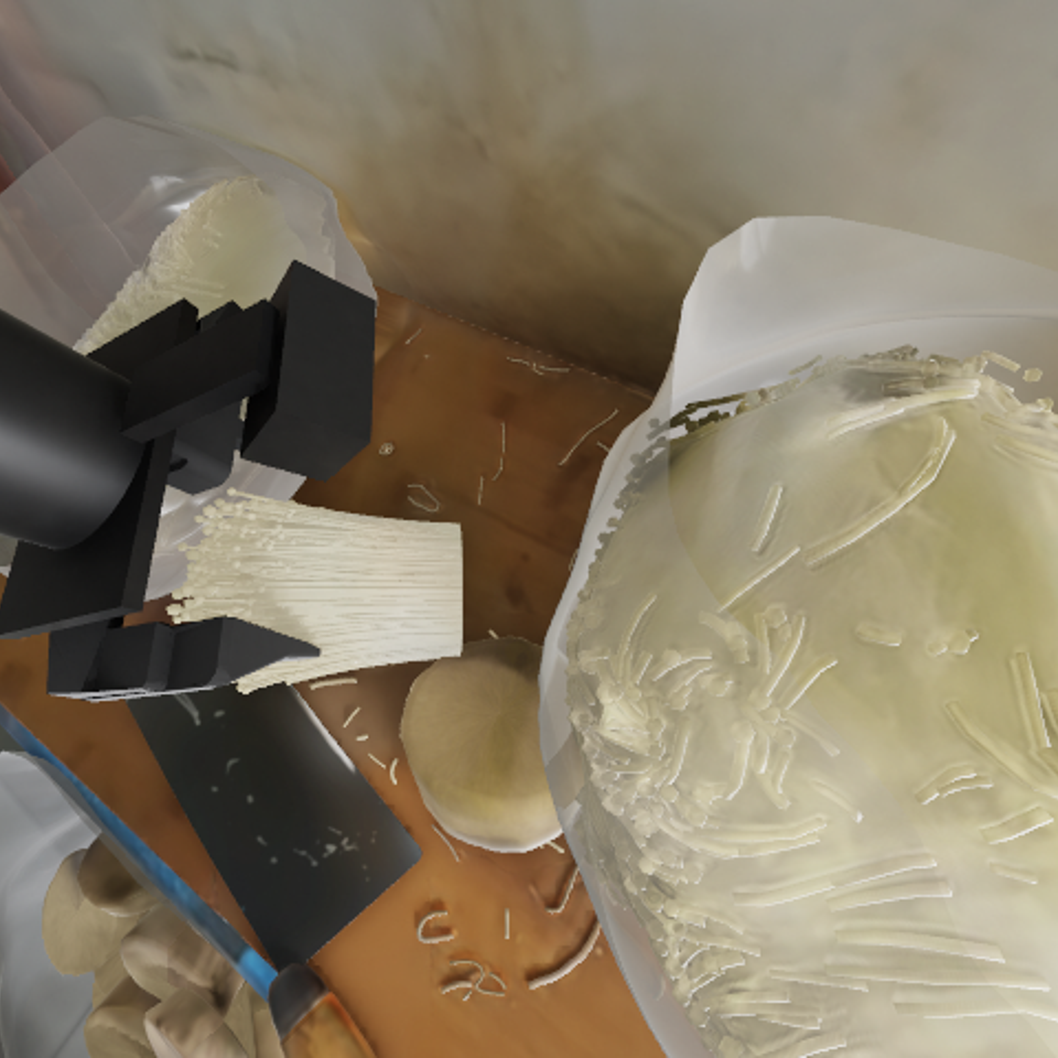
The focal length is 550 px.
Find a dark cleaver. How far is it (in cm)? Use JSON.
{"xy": [285, 796], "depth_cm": 27.2}
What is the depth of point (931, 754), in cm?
12.4
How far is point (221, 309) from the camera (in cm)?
20.0
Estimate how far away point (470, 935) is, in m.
0.242
